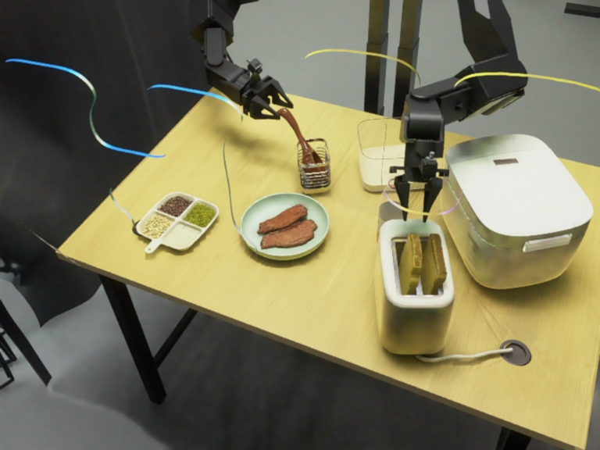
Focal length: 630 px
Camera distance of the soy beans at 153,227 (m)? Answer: Roughly 1.52 m.
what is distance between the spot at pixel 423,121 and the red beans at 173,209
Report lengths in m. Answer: Roughly 0.68 m.
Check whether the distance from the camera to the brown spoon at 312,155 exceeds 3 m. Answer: No.
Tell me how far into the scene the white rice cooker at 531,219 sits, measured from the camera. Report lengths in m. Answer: Roughly 1.23 m.
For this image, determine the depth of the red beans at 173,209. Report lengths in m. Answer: Roughly 1.55 m.
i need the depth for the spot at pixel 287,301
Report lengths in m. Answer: Roughly 1.36 m.
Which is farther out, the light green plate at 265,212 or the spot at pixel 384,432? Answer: The spot at pixel 384,432.
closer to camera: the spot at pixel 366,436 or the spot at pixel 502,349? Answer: The spot at pixel 502,349.
